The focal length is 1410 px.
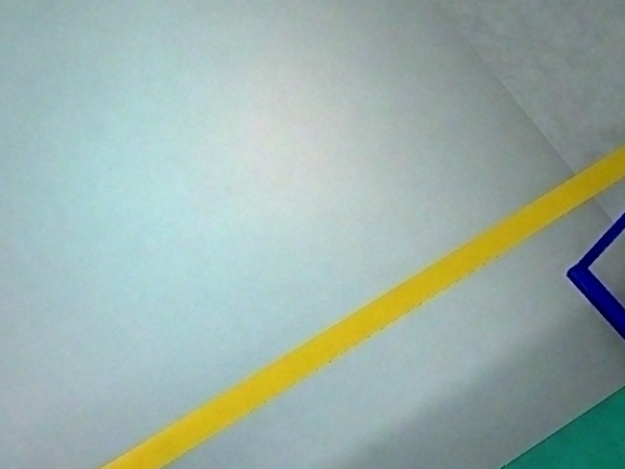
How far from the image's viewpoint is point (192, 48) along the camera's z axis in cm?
306.9

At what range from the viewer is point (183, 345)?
8.959ft

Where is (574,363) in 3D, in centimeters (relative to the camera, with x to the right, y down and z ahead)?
(53.7, 26.3, 286.6)

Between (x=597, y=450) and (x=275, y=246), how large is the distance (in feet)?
3.405

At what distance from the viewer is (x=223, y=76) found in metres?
3.049

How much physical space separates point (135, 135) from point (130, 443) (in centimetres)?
67.4

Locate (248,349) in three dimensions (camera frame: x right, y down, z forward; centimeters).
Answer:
(-12.4, 22.5, 275.1)

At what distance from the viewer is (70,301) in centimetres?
273.3

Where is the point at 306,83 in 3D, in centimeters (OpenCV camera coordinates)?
(-1.2, -32.4, 307.8)

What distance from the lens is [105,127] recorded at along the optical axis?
2934mm

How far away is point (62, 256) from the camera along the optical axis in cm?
277.6

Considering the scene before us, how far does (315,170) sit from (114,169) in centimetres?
41.7

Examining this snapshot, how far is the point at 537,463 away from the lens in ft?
6.475

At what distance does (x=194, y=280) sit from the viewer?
2.802 meters

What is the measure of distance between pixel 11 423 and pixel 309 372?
57.7cm

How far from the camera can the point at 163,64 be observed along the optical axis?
9.957 ft
